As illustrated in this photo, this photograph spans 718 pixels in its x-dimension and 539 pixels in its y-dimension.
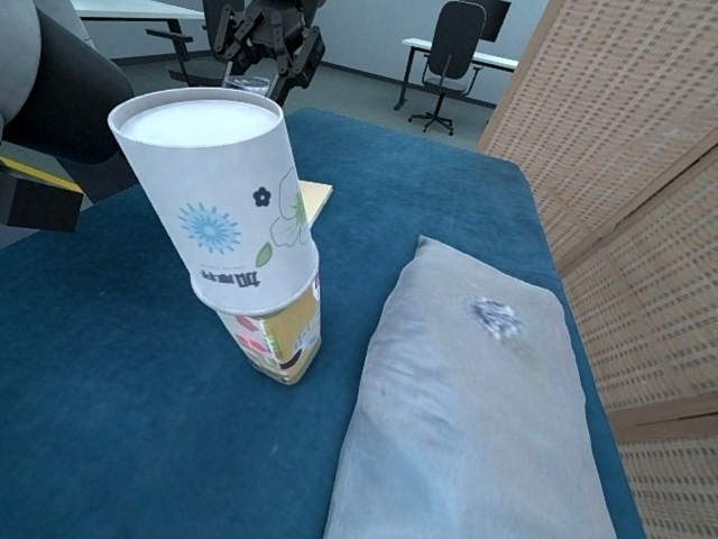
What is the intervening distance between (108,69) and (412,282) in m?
0.279

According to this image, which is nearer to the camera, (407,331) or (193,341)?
(407,331)

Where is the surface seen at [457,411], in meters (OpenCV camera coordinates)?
(0.076, 0.110, 0.181)

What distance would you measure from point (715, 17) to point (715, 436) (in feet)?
2.611

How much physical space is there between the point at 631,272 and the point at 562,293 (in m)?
0.526

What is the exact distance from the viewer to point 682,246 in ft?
1.789

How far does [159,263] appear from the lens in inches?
11.41

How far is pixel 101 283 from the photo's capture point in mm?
262

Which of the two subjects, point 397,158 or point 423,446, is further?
point 397,158

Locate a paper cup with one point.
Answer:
(230, 161)

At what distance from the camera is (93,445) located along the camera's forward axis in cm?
17.7

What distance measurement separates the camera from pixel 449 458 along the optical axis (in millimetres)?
166

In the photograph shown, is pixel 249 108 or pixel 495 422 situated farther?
pixel 495 422

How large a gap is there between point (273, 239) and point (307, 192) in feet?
1.151

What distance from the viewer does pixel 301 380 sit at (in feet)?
0.739

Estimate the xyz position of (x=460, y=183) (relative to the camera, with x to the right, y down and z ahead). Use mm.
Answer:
(237, -200, 543)

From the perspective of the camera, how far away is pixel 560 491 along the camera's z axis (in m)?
0.168

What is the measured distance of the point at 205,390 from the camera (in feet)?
0.687
